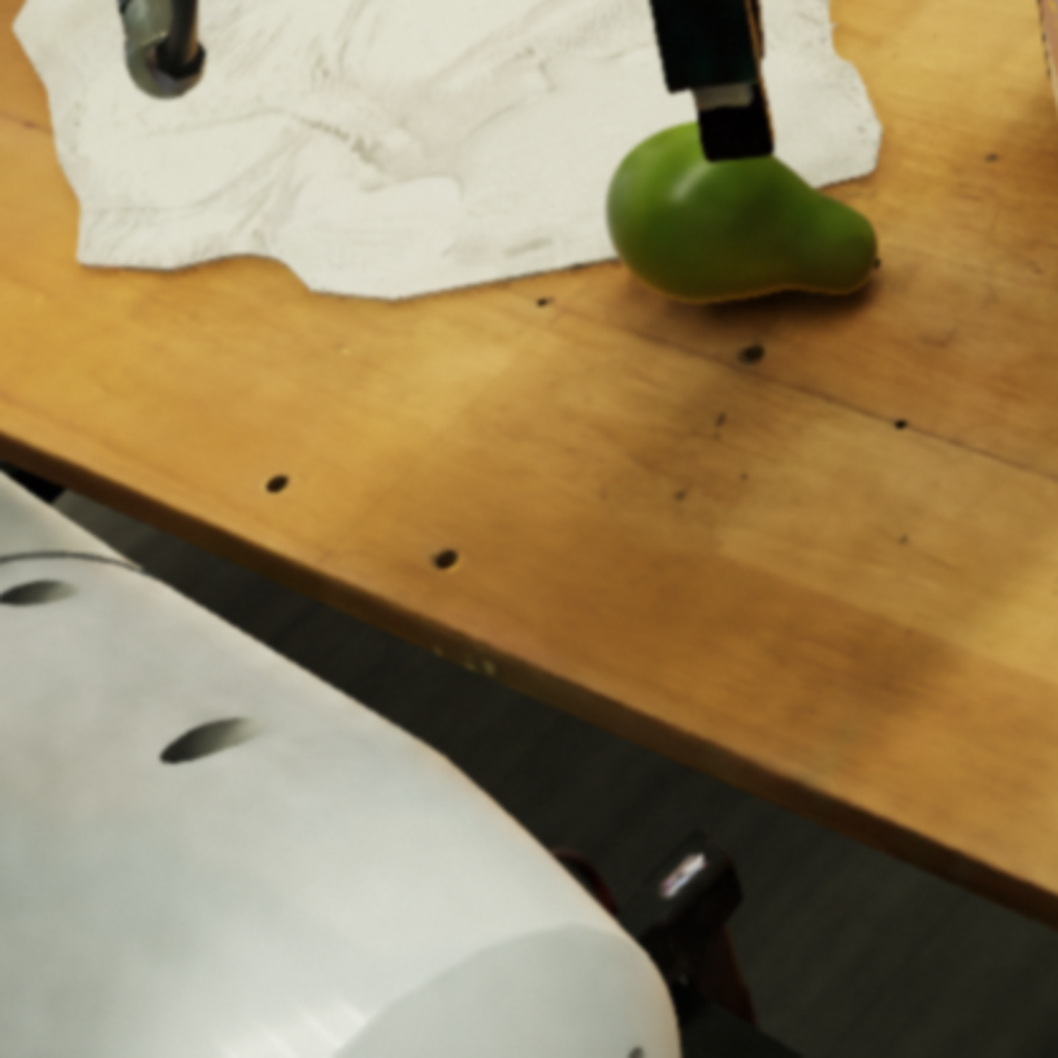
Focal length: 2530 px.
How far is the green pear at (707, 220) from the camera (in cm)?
90.9
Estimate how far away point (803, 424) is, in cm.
87.9
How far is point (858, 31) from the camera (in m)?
1.053
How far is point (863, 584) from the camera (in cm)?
81.8
